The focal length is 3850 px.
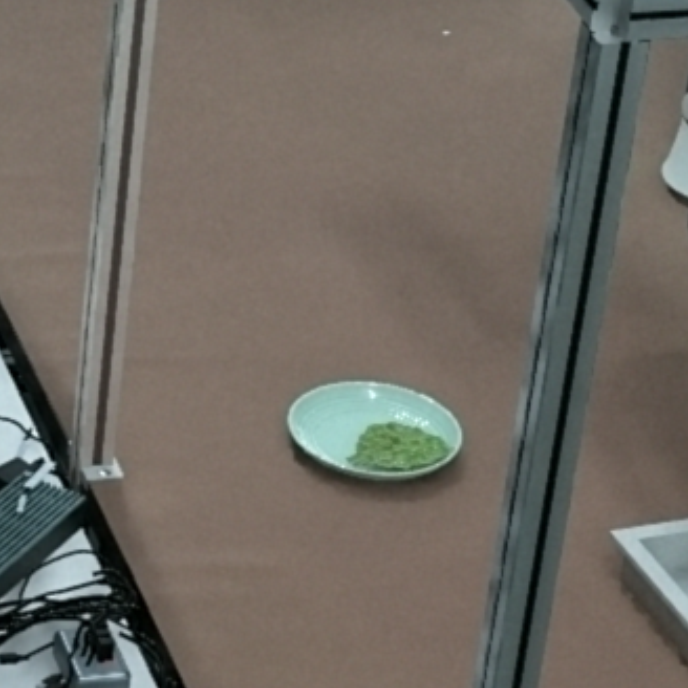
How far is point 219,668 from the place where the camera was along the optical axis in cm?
398.0

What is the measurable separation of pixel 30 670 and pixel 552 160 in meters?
1.387

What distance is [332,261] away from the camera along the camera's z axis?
477.9cm

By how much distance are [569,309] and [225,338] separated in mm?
1743

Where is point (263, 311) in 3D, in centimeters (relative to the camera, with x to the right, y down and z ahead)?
(-9.7, -3.9, 465.2)

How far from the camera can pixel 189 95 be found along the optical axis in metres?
5.125

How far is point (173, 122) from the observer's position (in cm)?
505.1

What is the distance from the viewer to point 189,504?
167.35 inches

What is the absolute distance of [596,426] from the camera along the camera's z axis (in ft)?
14.788

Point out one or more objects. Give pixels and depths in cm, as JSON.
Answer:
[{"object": "tub", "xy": [674, 554], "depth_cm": 423.3}, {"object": "lettuce", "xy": [374, 441], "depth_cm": 439.7}]

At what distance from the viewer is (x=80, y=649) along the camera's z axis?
12.963 ft

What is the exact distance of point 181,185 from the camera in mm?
4904

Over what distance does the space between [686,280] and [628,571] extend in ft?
2.364

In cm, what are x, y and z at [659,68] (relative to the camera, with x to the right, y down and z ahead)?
(43.5, -38.0, 535.5)
